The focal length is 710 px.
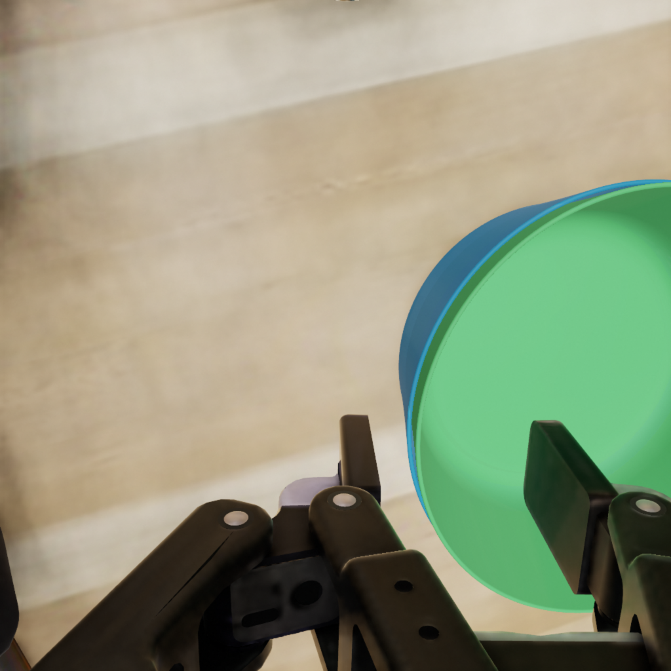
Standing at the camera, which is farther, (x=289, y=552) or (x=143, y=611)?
(x=289, y=552)

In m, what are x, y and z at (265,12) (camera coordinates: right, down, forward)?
(-0.018, -0.085, 0.186)

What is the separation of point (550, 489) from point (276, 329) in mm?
95

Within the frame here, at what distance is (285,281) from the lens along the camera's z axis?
210mm

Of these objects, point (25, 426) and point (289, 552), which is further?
point (25, 426)

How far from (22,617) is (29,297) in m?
0.106

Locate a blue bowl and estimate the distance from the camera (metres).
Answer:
(422, 326), 0.186 metres

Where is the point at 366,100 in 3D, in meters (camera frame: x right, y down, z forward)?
(0.009, -0.066, 0.198)

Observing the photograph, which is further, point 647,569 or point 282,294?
point 282,294

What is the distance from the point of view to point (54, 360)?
20.3 centimetres

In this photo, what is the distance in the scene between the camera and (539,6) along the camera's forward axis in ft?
0.657

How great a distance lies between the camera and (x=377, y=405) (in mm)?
228

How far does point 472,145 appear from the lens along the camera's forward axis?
0.684ft

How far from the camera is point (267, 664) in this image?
9.89 inches

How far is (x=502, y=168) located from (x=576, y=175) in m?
0.025

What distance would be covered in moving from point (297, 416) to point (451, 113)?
4.04 inches

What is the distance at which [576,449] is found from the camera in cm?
14.9

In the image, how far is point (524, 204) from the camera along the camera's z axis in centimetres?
21.8
